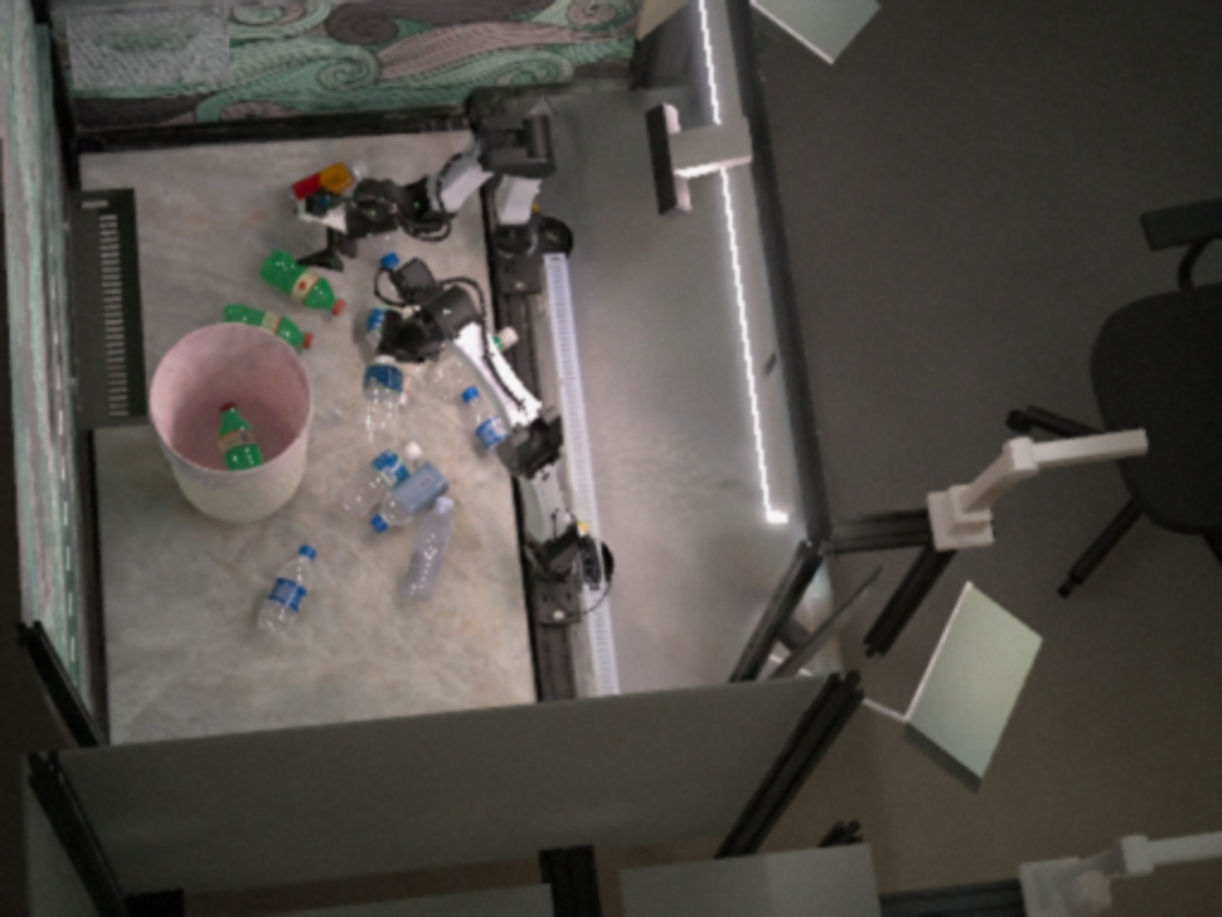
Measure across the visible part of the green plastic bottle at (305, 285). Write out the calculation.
Actual size ≈ 14.1 cm
Edges: (264, 260), (333, 303)
Size in pixels = √((333 − 264)² + (303 − 260)²) = 81 px
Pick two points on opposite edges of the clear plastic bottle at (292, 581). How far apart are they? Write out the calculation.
Actual size ≈ 14.1 cm
Edges: (269, 629), (305, 556)
Size in pixels = √((305 − 269)² + (629 − 556)²) = 81 px
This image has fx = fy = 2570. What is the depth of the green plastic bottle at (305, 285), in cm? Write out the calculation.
Depth = focal length × actual size / size in pixels = 2570 × 14.1 / 81 = 447.4 cm
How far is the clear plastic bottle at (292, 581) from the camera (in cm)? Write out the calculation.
Depth = focal length × actual size / size in pixels = 2570 × 14.1 / 81 = 447.4 cm
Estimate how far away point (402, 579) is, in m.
4.348
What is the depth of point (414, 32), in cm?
447.4
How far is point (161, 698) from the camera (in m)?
4.240
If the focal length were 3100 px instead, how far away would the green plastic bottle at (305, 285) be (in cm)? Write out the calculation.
Depth = focal length × actual size / size in pixels = 3100 × 14.1 / 81 = 539.6 cm
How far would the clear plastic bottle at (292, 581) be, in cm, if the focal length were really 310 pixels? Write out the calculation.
Depth = focal length × actual size / size in pixels = 310 × 14.1 / 81 = 54.0 cm
